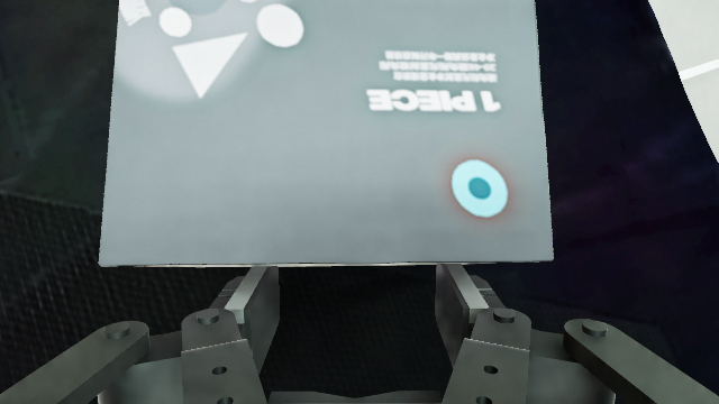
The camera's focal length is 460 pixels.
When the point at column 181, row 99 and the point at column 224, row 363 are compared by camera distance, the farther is the point at column 181, row 99.
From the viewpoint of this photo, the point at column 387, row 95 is 0.111 metres away.
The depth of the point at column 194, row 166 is 0.109 metres.
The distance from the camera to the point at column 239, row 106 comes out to 0.111 metres.
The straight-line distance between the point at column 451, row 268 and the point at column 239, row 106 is 0.078 metres.
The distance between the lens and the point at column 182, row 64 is 0.112 metres.
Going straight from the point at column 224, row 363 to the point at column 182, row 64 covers 0.073 metres.
